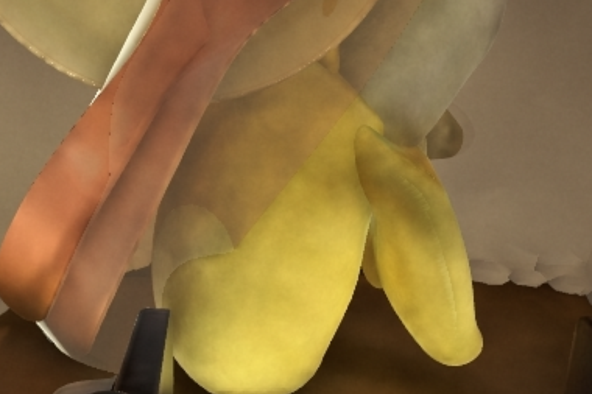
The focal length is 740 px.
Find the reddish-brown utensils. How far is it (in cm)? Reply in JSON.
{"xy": [282, 55], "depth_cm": 12.6}
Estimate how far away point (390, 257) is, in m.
0.161
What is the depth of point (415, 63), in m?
0.148
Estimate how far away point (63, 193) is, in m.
0.163
